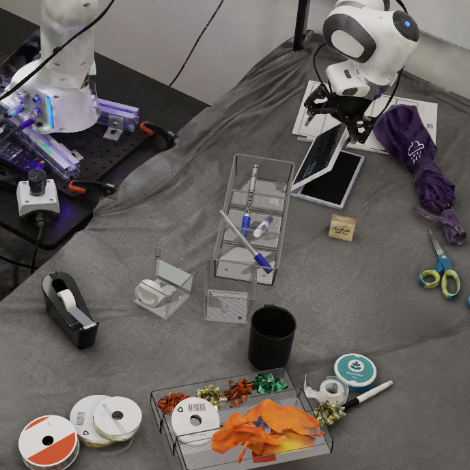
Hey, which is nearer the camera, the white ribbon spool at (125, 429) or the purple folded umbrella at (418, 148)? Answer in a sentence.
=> The white ribbon spool is the nearer one.
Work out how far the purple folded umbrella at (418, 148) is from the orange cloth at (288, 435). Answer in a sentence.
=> It comes to 3.0ft.
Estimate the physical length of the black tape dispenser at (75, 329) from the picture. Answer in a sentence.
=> I'd put the black tape dispenser at (75, 329) at 0.5ft.
